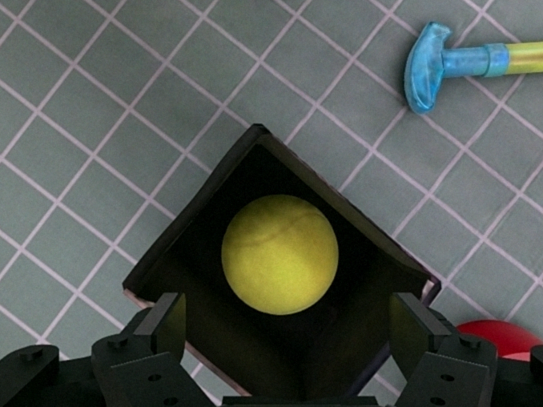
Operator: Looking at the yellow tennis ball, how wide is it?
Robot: 6.3 cm
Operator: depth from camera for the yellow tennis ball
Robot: 21.7 cm
